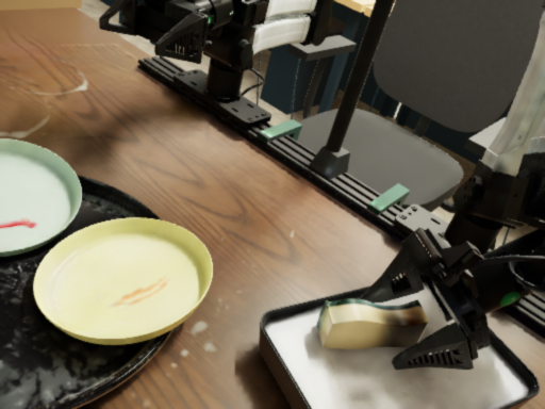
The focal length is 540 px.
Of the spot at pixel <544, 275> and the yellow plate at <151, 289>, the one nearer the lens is the spot at pixel <544, 275>.
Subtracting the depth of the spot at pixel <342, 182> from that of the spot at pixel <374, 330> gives -301 mm.
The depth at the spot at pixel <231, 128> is 949 mm.
